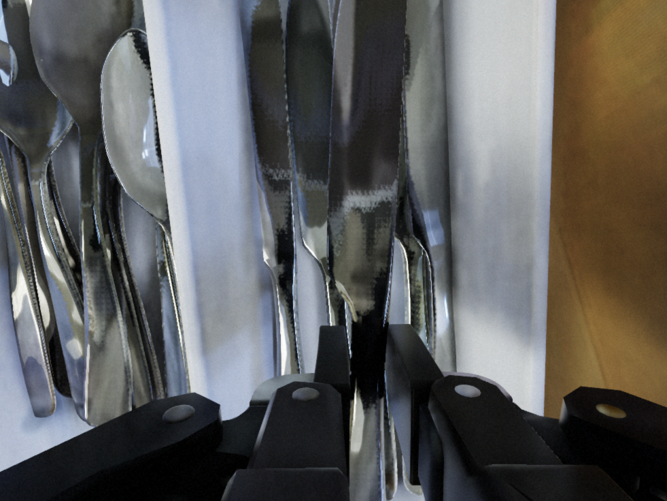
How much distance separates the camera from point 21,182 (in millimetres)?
128

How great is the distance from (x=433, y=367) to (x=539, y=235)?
0.162 feet

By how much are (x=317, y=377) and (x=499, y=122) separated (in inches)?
3.49

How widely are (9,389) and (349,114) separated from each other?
0.159m

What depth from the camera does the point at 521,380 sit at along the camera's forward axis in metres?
0.104

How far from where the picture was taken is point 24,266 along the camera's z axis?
134 mm

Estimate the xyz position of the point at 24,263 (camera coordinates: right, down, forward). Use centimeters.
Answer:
(-11.5, 0.5, 13.4)

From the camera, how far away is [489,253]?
115 millimetres

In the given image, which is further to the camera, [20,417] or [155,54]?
[20,417]

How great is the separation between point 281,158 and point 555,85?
0.352ft

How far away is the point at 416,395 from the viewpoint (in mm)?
66

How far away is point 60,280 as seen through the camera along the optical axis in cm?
12.8

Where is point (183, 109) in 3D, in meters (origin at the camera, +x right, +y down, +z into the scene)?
(-0.039, -0.037, 0.094)

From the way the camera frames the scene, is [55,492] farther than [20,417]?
No

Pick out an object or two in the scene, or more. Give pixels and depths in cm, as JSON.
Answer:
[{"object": "knife", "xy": [363, 256], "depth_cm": 9.8}, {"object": "cutlery", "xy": [37, 361], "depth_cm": 13.9}]

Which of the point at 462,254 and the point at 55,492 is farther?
the point at 462,254

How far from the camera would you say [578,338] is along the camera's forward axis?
0.129m

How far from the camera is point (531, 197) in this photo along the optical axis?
0.094 metres
